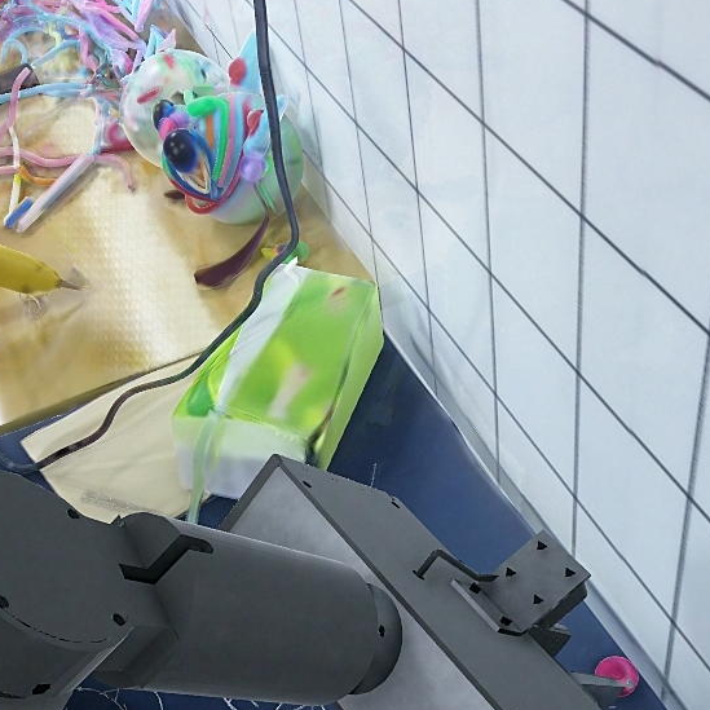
Prompt: The spot at pixel column 164, row 594 is it farther from camera than the spot at pixel column 330, row 548?
a) No
b) Yes
Response: a

Prompt: How much extra depth does the spot at pixel column 173, row 148 have over the spot at pixel column 48, row 594?
a) 130.6cm
b) 34.5cm
c) 67.1cm
d) 17.8cm
Response: c

Prompt: Using depth, how far is the spot at pixel column 48, row 594 from the spot at pixel column 173, row 148?
a) 71.1cm
b) 214.2cm
c) 123.4cm
d) 371.7cm
Response: a

Prompt: The spot at pixel column 53, row 182 — depth?
a) 108.5cm
b) 230.0cm
c) 158.0cm
d) 334.9cm
Response: a

Prompt: Depth of the spot at pixel column 546, row 656 from the viewer?
a) 89.8cm
b) 42.7cm
Response: b

Prompt: Checking: how far is the spot at pixel column 228, row 269 from my camera right now?
a) 95.4cm
b) 207.3cm
c) 140.6cm
Response: a

